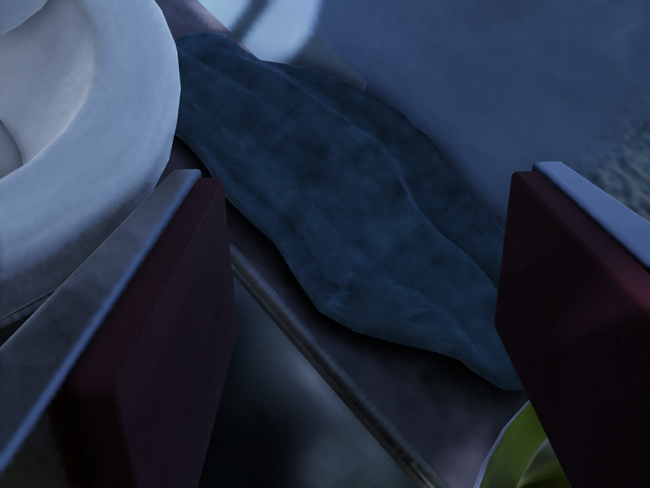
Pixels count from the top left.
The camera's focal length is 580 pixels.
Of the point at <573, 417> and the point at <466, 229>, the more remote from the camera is the point at <466, 229>.
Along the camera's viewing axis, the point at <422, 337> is 11.8 centimetres out.
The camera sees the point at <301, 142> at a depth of 13.5 centimetres.
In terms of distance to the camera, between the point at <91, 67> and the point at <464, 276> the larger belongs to the point at <464, 276>.
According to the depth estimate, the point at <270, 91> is 14.1 centimetres from the camera.
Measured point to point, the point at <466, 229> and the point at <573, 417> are 8.4 centimetres apart.
